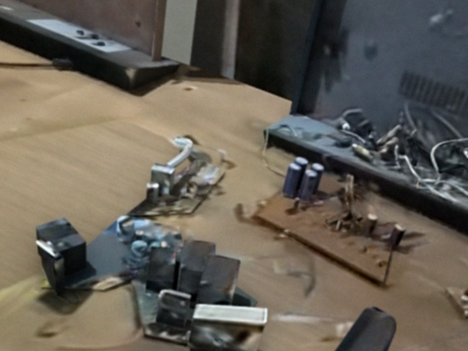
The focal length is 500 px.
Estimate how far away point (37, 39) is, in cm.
65.2
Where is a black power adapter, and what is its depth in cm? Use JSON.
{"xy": [367, 346], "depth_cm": 28.8}
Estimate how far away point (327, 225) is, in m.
0.50
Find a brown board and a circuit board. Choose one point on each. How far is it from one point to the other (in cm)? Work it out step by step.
Brown board: at (365, 240), depth ≈ 49.4 cm
Circuit board: at (207, 281), depth ≈ 35.1 cm
Offset in the image plane ≈ 13.2 cm
Depth offset = 49.4 − 35.1 = 14.3 cm
Straight-line distance = √(offset in the image plane² + depth offset²) = √(13.2² + 14.3²) = 19.5 cm
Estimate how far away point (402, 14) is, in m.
0.58
